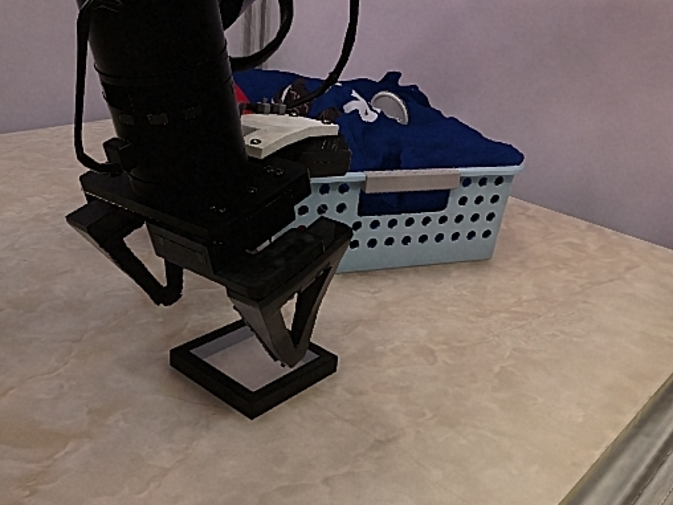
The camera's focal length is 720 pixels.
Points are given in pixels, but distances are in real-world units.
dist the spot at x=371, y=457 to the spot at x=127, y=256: 16.9 centimetres.
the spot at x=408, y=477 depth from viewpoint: 35.6 centimetres.
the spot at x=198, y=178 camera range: 32.3 centimetres.
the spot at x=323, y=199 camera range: 51.5 centimetres.
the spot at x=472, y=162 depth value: 58.6 centimetres.
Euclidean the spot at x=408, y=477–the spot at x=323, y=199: 22.2 centimetres.
